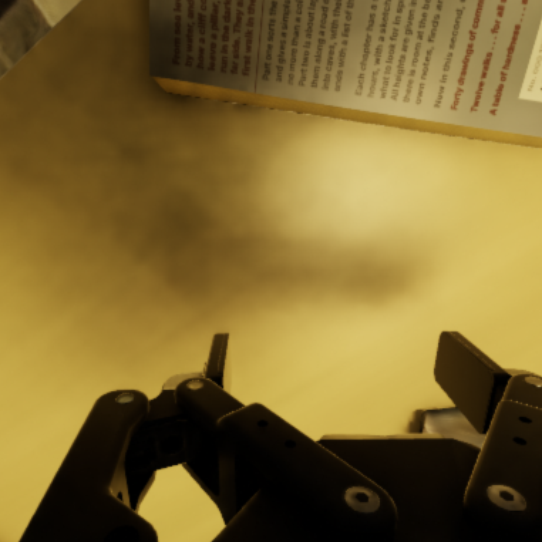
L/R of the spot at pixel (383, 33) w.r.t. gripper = Right
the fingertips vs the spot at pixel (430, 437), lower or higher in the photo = Higher
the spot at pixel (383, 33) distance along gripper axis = 0.012 m
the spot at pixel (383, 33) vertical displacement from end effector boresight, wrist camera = Up by 0.114 m
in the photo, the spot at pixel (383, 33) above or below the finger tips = Above
